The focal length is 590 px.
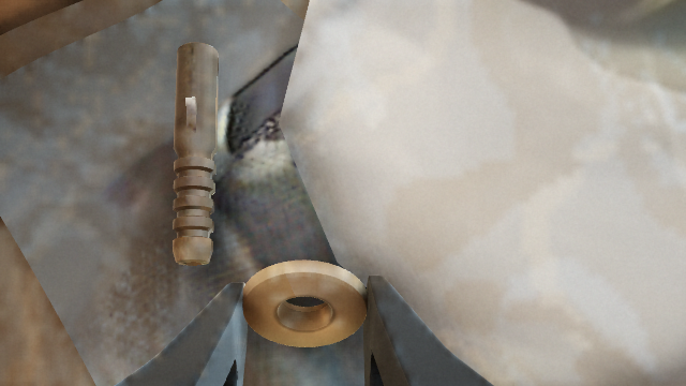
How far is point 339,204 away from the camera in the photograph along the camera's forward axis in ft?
0.466

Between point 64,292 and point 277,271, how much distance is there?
0.245 feet

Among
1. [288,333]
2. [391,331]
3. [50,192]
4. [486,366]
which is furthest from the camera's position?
[50,192]

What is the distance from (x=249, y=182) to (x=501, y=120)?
2.53 inches

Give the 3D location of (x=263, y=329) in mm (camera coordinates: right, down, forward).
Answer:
(-15, 26, 113)

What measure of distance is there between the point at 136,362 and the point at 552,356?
0.316 ft

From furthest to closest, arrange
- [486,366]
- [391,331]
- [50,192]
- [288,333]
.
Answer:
1. [50,192]
2. [486,366]
3. [288,333]
4. [391,331]

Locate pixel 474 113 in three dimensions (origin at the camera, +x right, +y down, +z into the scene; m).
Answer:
(0.032, -0.020, 0.146)

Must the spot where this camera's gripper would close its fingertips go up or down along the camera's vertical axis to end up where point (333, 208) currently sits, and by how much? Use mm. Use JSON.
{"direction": "up", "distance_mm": 18}

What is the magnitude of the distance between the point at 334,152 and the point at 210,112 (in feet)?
0.102

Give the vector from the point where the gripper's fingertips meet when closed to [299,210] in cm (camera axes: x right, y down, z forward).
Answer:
(-0.3, -1.8, 2.9)

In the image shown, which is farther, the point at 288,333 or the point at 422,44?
the point at 422,44

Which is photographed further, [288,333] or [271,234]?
[271,234]

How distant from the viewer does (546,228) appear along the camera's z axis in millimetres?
141

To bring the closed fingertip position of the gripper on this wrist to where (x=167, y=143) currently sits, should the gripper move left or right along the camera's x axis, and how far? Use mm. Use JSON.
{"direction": "left", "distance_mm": 39}

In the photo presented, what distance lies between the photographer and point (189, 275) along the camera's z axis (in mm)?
141

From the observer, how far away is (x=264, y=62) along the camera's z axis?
0.166 meters

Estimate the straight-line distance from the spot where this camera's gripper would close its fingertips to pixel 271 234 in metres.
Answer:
0.032

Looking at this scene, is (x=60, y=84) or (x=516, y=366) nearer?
(x=516, y=366)

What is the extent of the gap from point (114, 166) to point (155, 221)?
0.072 feet

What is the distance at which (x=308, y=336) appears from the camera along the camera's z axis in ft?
0.376

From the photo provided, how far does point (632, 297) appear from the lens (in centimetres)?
13.9

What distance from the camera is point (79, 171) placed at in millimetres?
158

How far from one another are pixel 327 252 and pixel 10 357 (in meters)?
0.084

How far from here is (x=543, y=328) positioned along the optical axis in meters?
0.138

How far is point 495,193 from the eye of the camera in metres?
0.143

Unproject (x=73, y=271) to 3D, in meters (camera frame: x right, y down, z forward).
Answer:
(-0.068, 0.020, 0.149)
